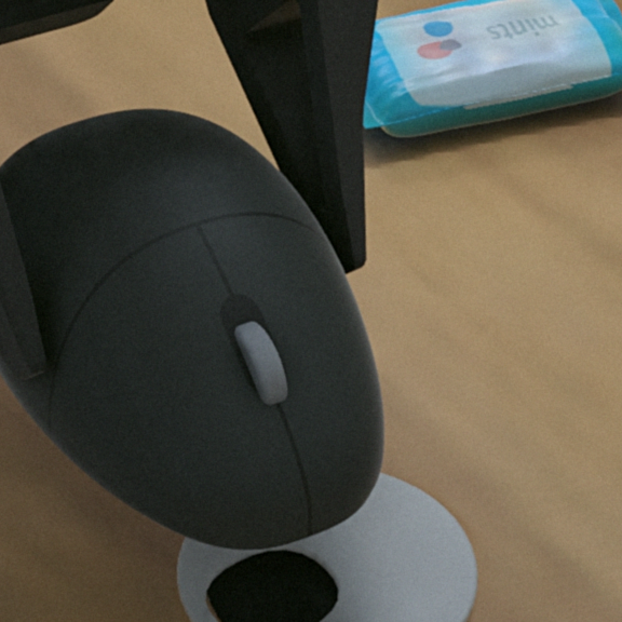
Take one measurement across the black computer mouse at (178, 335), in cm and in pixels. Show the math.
Physical size ≈ 7.3 cm
Opposite edges: (27, 411), (336, 256)
Size in pixels = √((336 - 27)² + (411 - 256)²) = 346 px
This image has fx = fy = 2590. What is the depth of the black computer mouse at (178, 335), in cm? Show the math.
Depth = focal length · physical size / size in pixels = 2590 · 7.3 / 346 = 54.6 cm
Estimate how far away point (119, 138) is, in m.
0.55
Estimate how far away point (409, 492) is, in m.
0.61
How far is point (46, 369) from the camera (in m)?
0.54
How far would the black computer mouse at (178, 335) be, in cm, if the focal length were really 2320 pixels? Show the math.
Depth = focal length · physical size / size in pixels = 2320 · 7.3 / 346 = 48.9 cm
